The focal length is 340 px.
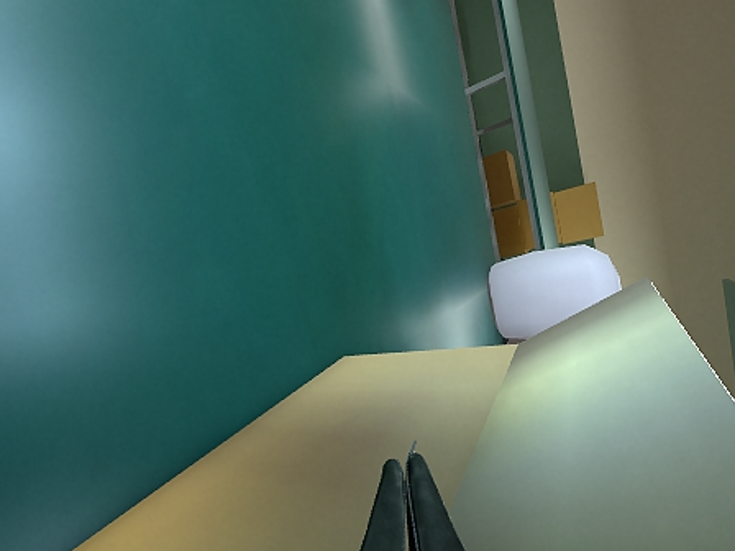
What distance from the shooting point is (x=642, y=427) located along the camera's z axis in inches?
4.37

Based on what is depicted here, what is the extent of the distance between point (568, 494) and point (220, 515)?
0.185 metres

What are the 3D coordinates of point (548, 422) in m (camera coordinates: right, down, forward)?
(0.090, 0.076, 0.154)

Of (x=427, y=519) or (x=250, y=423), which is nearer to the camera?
(x=427, y=519)

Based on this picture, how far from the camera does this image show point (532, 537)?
0.101 m

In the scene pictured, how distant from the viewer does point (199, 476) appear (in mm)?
243

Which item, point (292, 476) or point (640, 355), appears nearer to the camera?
point (640, 355)

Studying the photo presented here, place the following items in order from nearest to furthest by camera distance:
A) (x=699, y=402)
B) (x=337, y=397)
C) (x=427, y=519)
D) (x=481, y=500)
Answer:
(x=427, y=519) < (x=699, y=402) < (x=481, y=500) < (x=337, y=397)

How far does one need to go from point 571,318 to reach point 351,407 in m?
0.197

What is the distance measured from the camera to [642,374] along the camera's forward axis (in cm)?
13.8

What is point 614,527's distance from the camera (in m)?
0.085

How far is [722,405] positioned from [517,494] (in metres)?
0.076

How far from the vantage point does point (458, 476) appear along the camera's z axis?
163mm

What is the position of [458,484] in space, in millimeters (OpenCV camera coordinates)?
(47, 107, 157)

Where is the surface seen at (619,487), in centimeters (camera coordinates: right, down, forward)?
(8.0, 6.9, 9.5)

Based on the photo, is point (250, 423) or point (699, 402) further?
point (250, 423)

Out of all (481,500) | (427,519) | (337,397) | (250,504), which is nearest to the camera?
(427,519)

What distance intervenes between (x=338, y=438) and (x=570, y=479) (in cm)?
16.0

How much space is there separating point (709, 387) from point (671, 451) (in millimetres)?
32

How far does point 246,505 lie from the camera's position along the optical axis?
0.634 feet

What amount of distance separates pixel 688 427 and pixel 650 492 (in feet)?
0.093

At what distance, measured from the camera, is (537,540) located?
0.323 ft

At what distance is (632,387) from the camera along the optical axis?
0.441 feet
